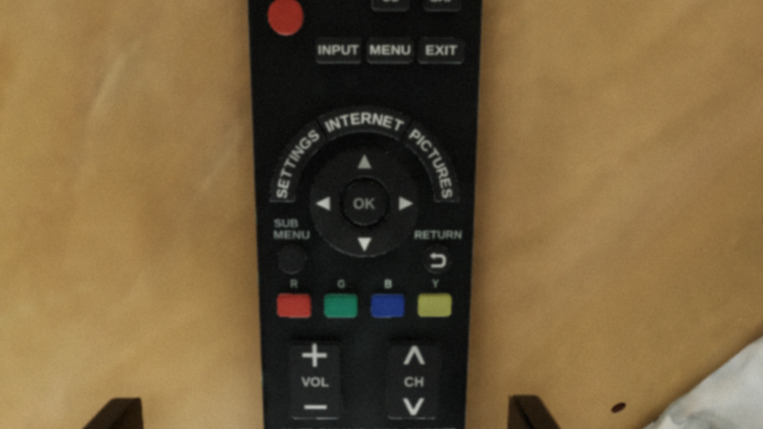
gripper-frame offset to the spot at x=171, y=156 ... left 0.042m, up 0.064m, forward 0.016m
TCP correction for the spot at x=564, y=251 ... right 0.063m, up 0.039m
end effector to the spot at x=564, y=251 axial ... 0.015m
